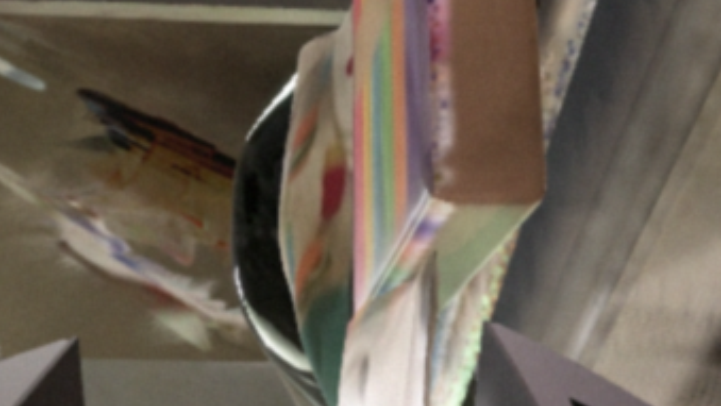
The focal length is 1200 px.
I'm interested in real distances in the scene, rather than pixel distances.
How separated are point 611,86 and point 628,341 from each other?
0.058m

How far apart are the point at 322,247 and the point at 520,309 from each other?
7.5cm

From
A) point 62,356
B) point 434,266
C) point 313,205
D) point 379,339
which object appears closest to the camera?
point 62,356

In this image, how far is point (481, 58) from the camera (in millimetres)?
182

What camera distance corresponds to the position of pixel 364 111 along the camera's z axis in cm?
26.4

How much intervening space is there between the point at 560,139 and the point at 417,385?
14.3 centimetres

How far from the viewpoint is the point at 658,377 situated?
0.939 ft

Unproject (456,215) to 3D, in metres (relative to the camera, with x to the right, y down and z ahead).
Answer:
(0.015, 0.002, 0.183)

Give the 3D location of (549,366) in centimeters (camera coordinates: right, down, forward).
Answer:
(2.0, 1.8, 13.1)

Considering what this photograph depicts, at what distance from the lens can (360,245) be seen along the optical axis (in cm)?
26.8

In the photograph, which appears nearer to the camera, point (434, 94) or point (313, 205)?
point (434, 94)

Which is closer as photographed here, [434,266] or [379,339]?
[434,266]

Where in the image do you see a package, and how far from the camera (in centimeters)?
(422,243), 20.0 centimeters

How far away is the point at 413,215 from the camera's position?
7.51 inches

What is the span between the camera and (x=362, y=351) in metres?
0.236

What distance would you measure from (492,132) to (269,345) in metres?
0.304

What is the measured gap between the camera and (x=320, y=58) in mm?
418

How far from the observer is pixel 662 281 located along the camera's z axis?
25.5 cm
